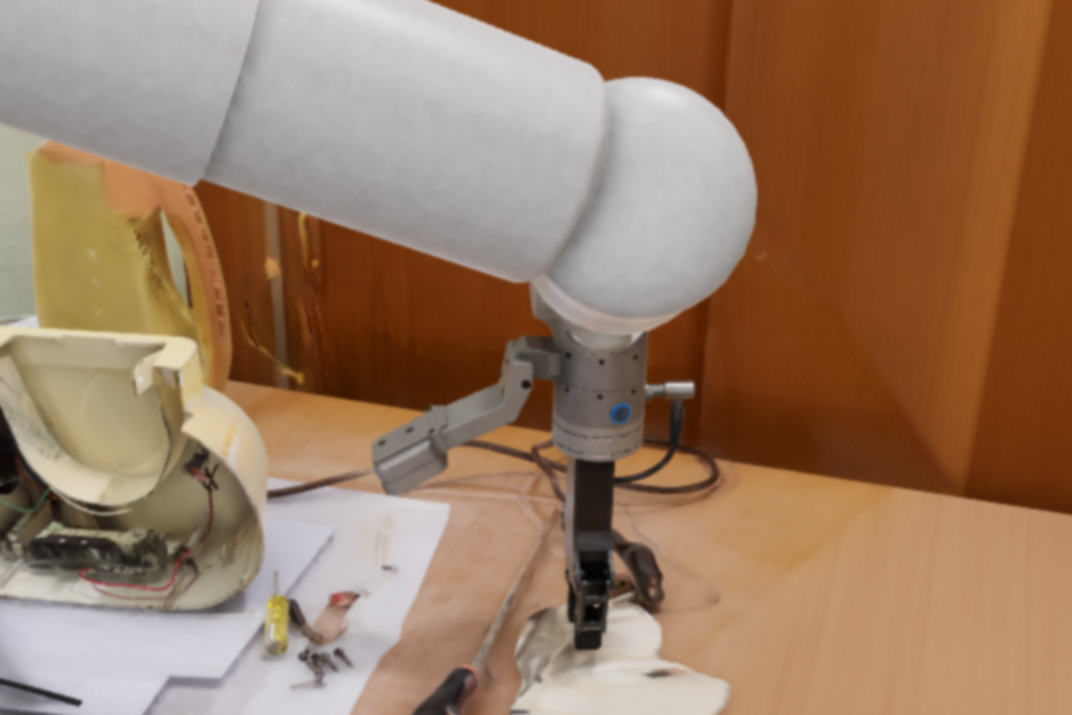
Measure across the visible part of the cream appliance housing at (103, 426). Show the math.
Actual size ~ 18.7 cm
Opposite edges: (93, 604), (109, 331)
Apparent size = sqrt((109 - 93)**2 + (604 - 331)**2) = 273 px
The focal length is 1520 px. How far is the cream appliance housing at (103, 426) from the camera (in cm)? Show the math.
Distance = focal length * actual size / apparent size = 1520 * 18.7 / 273 = 104.1 cm
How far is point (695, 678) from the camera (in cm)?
100.0
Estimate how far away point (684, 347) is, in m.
1.30
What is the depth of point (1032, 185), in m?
1.16
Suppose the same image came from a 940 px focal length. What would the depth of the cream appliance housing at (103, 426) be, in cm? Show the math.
Distance = focal length * actual size / apparent size = 940 * 18.7 / 273 = 64.4 cm
